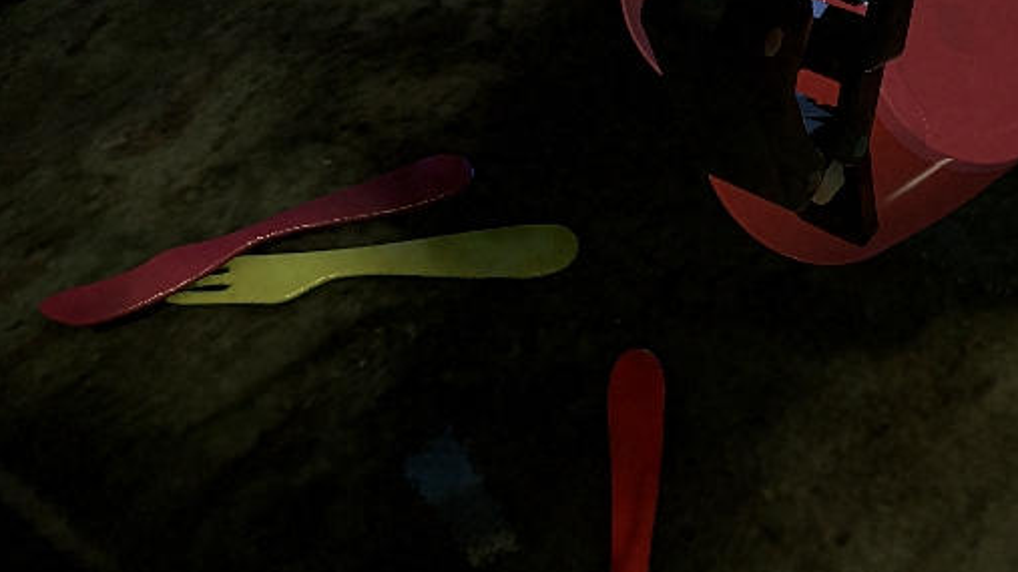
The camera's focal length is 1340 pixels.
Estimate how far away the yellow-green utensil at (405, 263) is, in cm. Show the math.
Actual span ≈ 15.3 cm
Edge pixels: (188, 286), (577, 246)
Span in the image = sqrt((577 - 188)^2 + (286 - 246)^2) = 391 px
Distance = focal length * actual span / span in the image = 1340 * 15.3 / 391 = 52.4 cm
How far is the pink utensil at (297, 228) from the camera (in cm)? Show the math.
Actual span ≈ 17.0 cm
Edge pixels: (48, 318), (470, 166)
Span in the image = sqrt((470 - 48)^2 + (318 - 166)^2) = 449 px
Distance = focal length * actual span / span in the image = 1340 * 17.0 / 449 = 50.7 cm
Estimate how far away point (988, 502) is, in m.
0.402
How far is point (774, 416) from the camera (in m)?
0.434
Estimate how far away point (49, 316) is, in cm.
51.0
